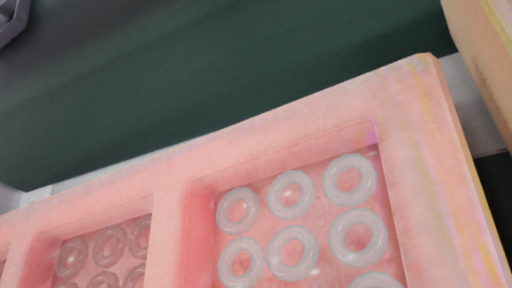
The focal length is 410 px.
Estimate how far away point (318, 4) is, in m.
0.223
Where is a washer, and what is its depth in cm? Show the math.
Position in the image: (275, 264)
Endpoints: (274, 275), (310, 231)
Size in the image = sqrt((310 - 274)^2 + (275 - 231)^2) = 57 px
Real size ≈ 1.6 cm
Distance from the camera = focal length * real size / size in the image = 410 * 1.6 / 57 = 11.5 cm
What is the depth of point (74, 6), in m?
0.402
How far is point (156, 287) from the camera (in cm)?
12.8
